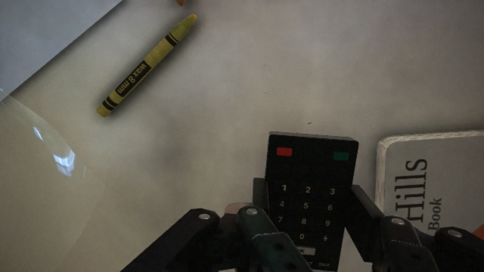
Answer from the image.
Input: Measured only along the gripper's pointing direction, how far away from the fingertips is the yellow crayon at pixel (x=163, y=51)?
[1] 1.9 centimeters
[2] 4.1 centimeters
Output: [2] 4.1 centimeters
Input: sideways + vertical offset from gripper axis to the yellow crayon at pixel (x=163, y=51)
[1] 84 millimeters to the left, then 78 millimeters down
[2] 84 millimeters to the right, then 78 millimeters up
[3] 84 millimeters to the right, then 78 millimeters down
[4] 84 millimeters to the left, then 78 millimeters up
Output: [4] 84 millimeters to the left, then 78 millimeters up
